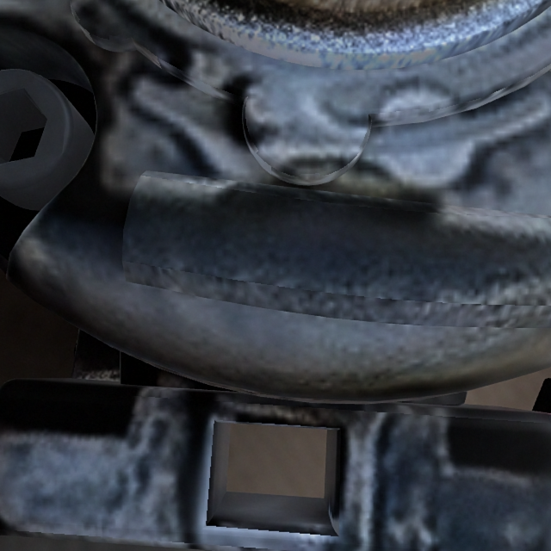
- Tell me the distance from the viewpoint to the spot at (9, 48). (Unit: cm) Return JSON.
- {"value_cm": 6.6}
- what depth is the spot at (5, 50) at
(Unit: cm) Return JSON.
- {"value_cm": 6.6}
- Tell me the distance between the spot at (340, 323) and the spot at (5, 50). (Unit: cm) Return JSON.
- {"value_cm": 4.4}
- What's the distance from my viewpoint to the spot at (139, 540) (cm)? Return JSON.
- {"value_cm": 8.0}
- What distance is the spot at (340, 323) from the camera at (cm)? Return JSON.
- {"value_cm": 5.8}
- what depth is the spot at (69, 434) at
(Unit: cm) Return JSON.
- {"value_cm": 8.2}
